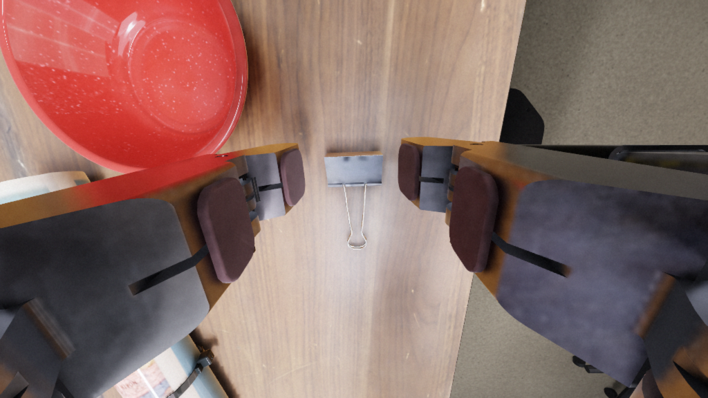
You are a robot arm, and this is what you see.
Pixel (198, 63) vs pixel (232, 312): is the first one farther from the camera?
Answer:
No
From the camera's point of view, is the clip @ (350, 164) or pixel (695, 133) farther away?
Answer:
pixel (695, 133)
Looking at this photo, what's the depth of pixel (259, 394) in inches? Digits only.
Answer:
11.3
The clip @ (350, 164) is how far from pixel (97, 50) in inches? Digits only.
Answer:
8.8
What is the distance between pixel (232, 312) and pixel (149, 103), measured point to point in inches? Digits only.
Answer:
9.1
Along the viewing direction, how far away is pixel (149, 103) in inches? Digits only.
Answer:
7.9
